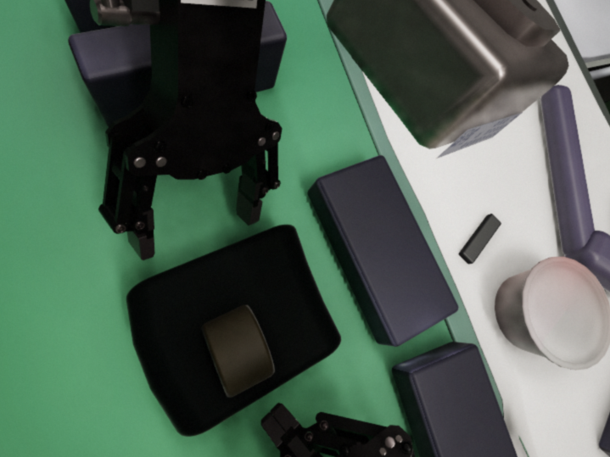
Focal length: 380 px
Could you estimate how far the small black bar at 488,232 is from the camera? (in cm) Digits only. 33.2
I'm trying to figure out if pixel 485,92 or the black tape dispenser at 193,352 is closer to the camera. Which? pixel 485,92
The dark rectangular block at 443,411 is how far from the camera? (in cm) Digits only. 26.3
